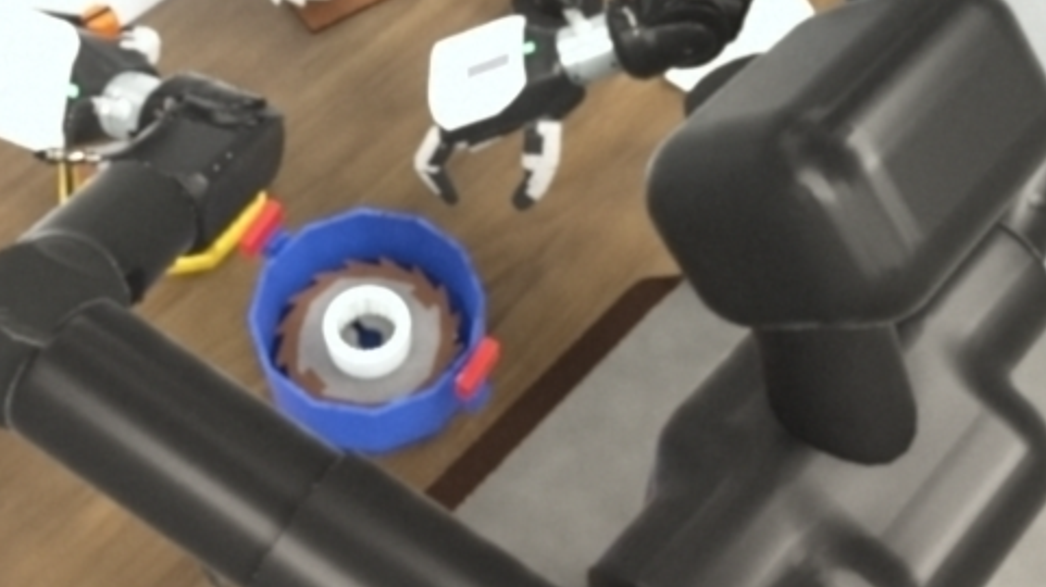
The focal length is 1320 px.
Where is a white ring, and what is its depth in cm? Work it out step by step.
Location: (375, 301)
Edges: (363, 289), (372, 375)
Span in pixels = sqrt((372 - 363)^2 + (375 - 289)^2) = 86 px
True span: about 7.2 cm
Distance from the camera = focal length * true span / span in pixels = 1320 * 7.2 / 86 = 110.5 cm
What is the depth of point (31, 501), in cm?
104.5
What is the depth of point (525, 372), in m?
1.132
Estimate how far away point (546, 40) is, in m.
1.010
